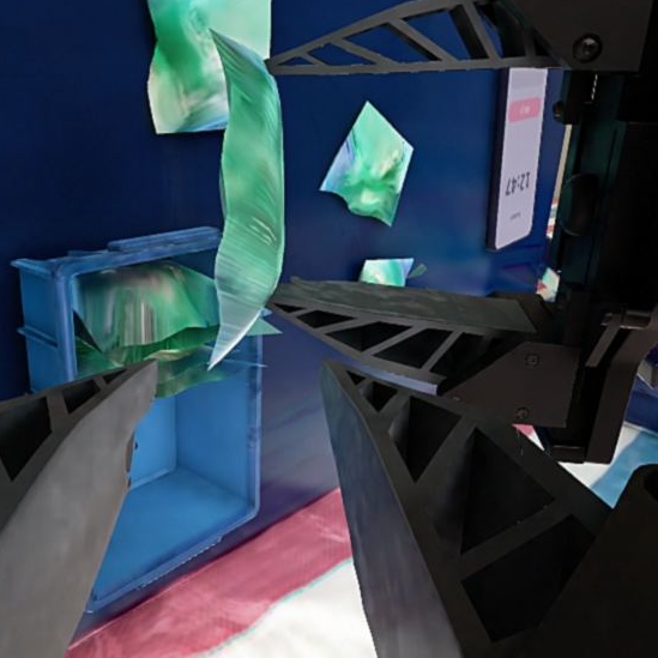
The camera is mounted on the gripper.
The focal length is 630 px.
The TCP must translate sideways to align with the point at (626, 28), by 8.0 cm to the right.
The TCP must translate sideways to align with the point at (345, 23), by 4.6 cm to the right.
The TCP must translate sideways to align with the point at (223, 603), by 2.3 cm to the left.
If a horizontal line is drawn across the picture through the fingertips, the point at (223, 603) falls below it.
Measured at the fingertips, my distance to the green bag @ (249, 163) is 5.3 cm.
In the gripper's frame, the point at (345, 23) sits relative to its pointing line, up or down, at 7.8 cm up.
